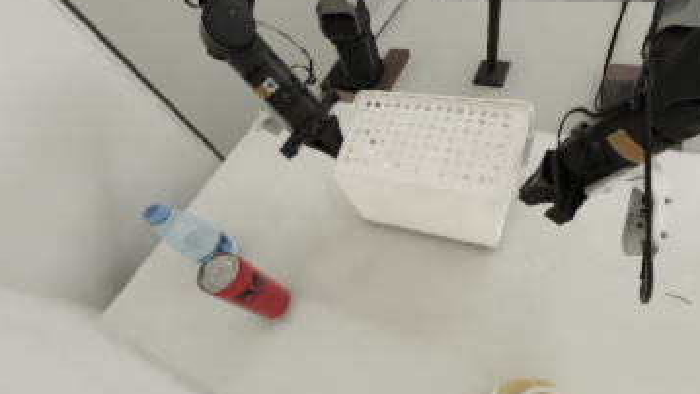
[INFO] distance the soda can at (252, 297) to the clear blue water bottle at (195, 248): 6 in.
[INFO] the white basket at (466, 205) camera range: 15 in.
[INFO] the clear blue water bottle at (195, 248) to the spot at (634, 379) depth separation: 9 in.
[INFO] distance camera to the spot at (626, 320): 15 in.
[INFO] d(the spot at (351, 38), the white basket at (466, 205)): 20 in.
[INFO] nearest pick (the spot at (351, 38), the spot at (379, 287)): The spot at (379, 287).
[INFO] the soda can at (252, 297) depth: 18 in.
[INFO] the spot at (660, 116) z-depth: 9 in.
